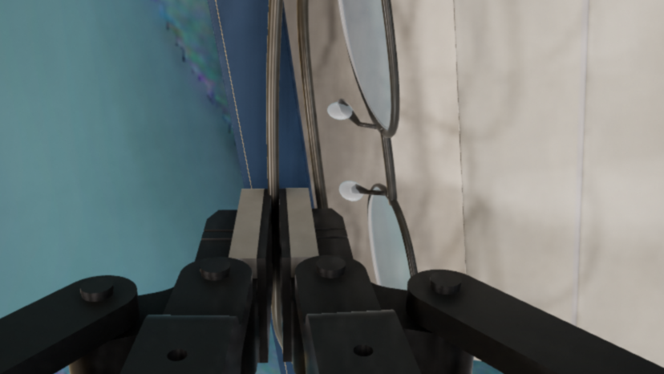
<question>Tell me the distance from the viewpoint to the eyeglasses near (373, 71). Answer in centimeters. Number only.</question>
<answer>15.7</answer>
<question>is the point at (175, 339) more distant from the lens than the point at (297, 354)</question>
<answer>nope</answer>
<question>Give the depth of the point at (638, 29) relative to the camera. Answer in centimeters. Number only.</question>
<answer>15.4</answer>
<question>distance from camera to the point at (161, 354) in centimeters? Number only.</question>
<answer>8.4</answer>
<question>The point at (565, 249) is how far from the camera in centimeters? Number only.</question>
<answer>18.3</answer>
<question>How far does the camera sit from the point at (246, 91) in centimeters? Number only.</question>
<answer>16.2</answer>
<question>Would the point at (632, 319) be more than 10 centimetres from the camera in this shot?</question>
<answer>yep</answer>
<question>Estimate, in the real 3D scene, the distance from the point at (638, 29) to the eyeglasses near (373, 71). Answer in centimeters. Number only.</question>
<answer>5.9</answer>
